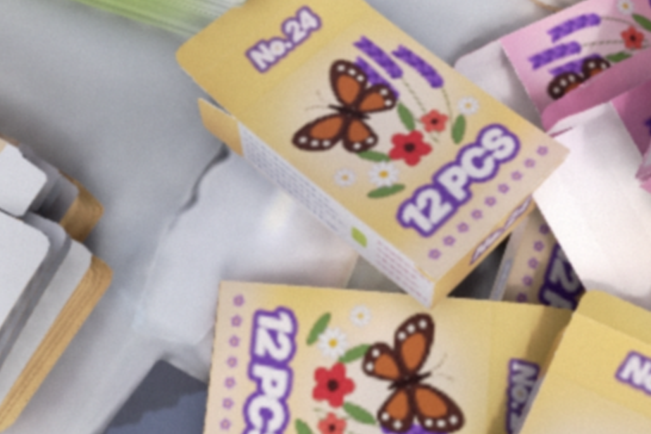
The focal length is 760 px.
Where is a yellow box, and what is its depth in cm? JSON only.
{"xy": [391, 178], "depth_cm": 24.2}
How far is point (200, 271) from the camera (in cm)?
26.5
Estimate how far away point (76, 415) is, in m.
0.254
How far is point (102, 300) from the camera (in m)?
0.260
